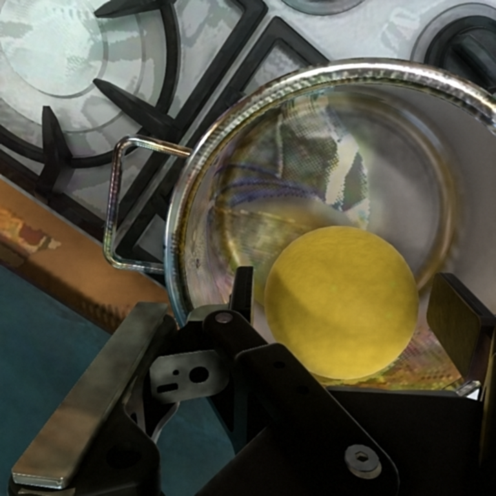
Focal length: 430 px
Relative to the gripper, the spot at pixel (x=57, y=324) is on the left.
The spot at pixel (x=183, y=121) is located 10 cm from the end effector's fingertips.
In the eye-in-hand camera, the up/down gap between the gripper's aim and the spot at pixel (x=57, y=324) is 3 cm down.
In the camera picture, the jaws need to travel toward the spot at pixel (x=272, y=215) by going up.
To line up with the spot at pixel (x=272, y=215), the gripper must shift left.
